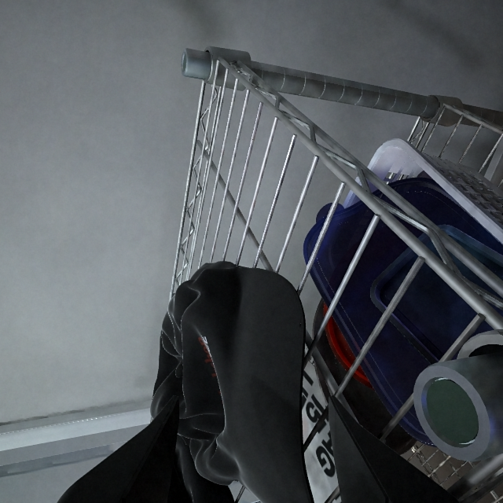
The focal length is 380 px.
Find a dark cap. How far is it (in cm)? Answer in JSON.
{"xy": [212, 332], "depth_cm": 26.4}
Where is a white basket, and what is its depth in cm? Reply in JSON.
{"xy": [400, 160], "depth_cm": 45.0}
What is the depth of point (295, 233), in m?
0.941
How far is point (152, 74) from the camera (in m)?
0.666
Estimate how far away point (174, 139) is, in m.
0.732
